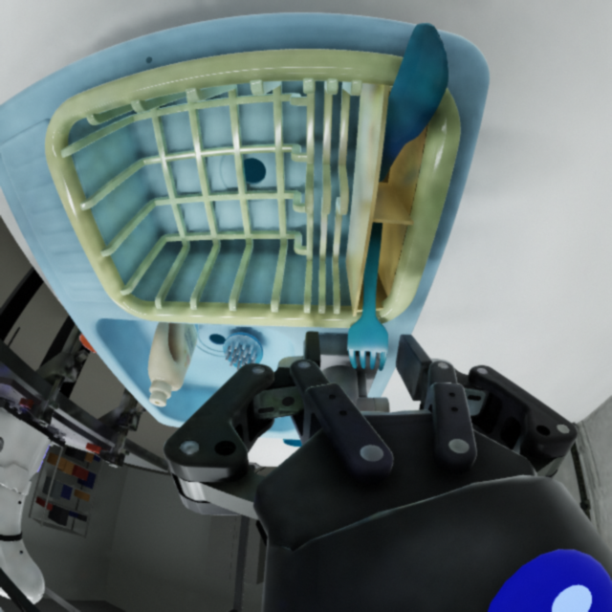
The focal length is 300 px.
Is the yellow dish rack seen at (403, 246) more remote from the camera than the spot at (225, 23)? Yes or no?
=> Yes.
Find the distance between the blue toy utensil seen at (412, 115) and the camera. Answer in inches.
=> 3.5
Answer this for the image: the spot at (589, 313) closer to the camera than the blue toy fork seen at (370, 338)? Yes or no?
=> No.
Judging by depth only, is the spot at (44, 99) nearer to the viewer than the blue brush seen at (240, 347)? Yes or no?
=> Yes.
